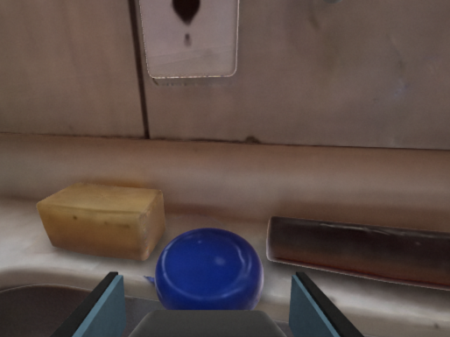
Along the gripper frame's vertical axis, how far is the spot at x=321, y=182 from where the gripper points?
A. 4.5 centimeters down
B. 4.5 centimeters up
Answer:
B
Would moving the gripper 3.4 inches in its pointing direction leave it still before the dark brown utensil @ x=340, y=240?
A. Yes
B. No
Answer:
B
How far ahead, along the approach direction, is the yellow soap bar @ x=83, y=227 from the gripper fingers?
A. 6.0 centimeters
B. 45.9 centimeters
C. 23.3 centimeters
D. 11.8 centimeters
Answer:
A
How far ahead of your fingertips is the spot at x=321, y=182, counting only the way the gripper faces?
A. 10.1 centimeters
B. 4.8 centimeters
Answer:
A
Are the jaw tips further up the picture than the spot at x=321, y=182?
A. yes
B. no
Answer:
B
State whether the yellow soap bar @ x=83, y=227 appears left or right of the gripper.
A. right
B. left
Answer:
B
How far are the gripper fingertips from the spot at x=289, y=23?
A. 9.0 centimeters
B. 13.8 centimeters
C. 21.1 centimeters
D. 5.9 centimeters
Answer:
C
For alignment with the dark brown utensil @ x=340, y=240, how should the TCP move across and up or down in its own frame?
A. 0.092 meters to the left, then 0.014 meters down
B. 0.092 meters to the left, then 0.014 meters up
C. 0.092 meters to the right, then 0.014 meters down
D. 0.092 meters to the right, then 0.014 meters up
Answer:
D
